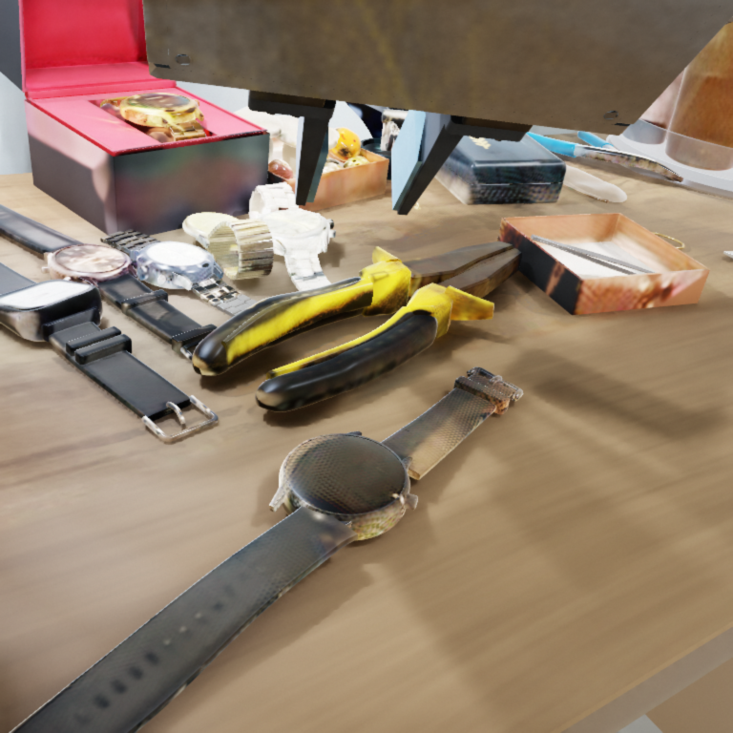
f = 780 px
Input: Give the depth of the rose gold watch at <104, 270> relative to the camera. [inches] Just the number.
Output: 15.0
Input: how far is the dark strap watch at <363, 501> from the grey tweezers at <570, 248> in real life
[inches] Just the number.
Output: 9.7
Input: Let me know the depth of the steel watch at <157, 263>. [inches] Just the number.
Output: 15.2
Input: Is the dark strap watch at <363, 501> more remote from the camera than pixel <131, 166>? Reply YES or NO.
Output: NO
